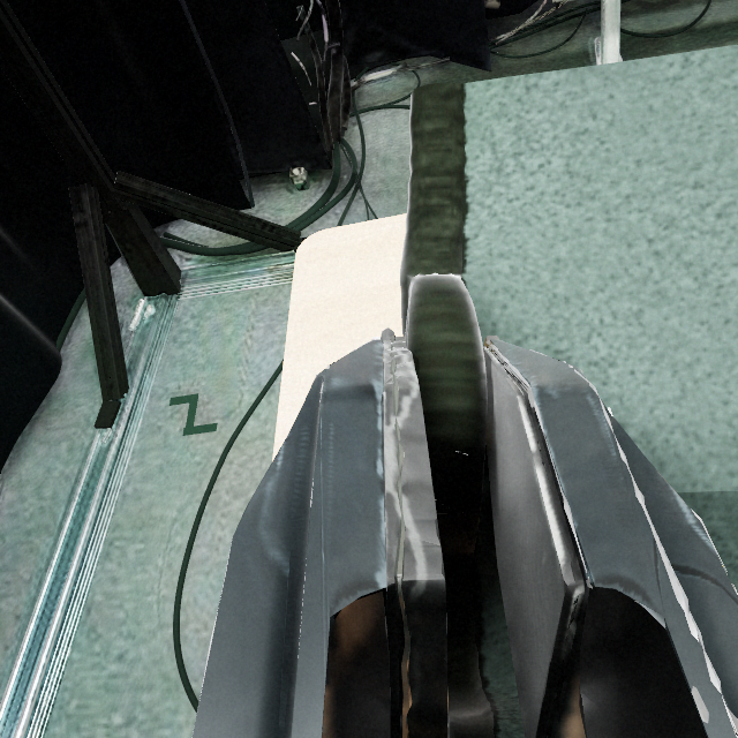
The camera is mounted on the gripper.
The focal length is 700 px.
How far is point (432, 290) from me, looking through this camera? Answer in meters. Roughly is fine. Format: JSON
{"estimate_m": 0.09}

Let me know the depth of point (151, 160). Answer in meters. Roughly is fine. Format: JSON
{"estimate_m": 1.61}

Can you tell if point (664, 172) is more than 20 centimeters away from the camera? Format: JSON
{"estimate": false}

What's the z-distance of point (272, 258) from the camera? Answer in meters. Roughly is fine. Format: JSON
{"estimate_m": 1.47}

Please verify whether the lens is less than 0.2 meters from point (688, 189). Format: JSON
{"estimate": true}

